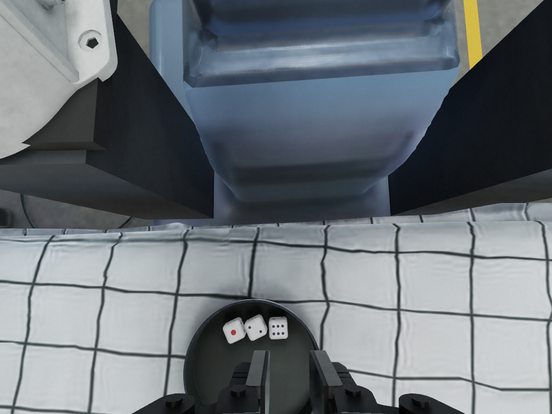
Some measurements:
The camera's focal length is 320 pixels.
Operator: Is the surface at (43, 50) or is the surface at (490, 99) the farther one from the camera?
Robot: surface at (490, 99)
Operator: Checking: how far is the white die near (230, 328) from my camera right now in centimetres? Round it.
Robot: 19
Operator: what depth is the surface at (185, 410) at
Answer in centimetres. Round it.
Robot: 9
Operator: How far back from the lens is the surface at (422, 217) in centimetres? Round it.
Robot: 31
